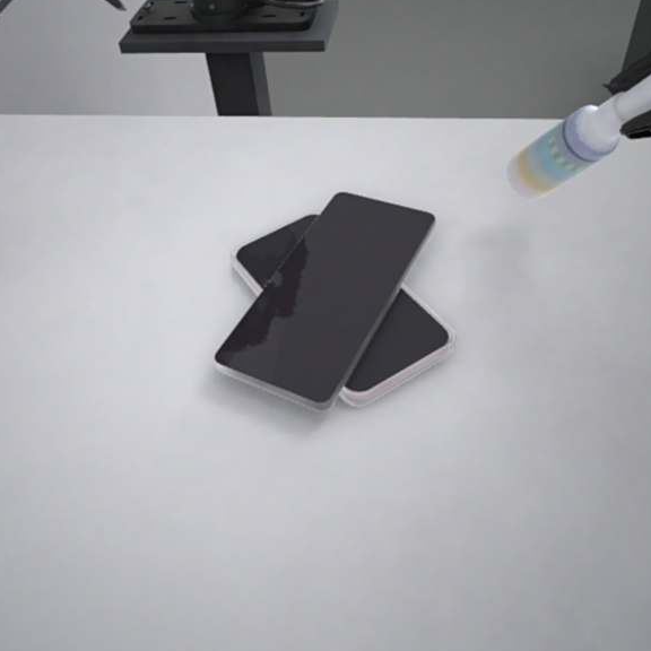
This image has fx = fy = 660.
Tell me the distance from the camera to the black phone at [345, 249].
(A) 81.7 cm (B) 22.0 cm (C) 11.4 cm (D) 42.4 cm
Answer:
D
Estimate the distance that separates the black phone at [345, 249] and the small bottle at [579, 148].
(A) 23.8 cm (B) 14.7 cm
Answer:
B
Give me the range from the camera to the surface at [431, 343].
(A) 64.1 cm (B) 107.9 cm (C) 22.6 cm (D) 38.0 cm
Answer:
D
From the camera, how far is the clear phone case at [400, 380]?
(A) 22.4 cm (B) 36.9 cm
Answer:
B
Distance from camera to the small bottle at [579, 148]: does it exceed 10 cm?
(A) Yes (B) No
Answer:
A
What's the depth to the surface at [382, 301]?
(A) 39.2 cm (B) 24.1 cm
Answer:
A
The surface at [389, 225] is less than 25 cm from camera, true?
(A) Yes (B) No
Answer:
B
